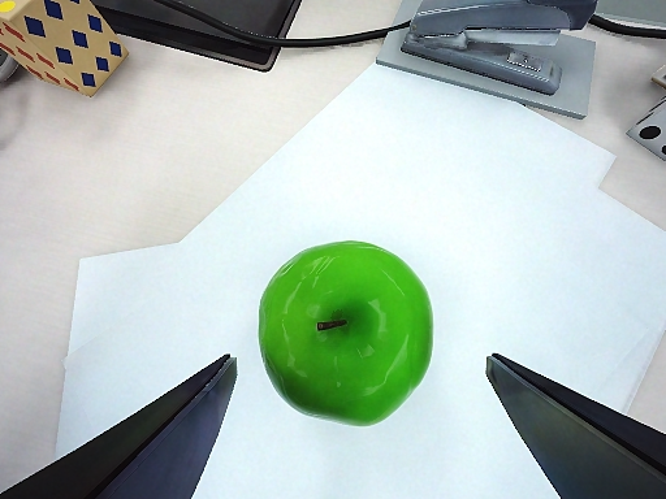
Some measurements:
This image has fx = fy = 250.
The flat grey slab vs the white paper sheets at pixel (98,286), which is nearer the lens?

white paper sheets

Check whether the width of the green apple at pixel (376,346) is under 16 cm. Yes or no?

Yes

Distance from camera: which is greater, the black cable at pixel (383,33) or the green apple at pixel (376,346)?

black cable

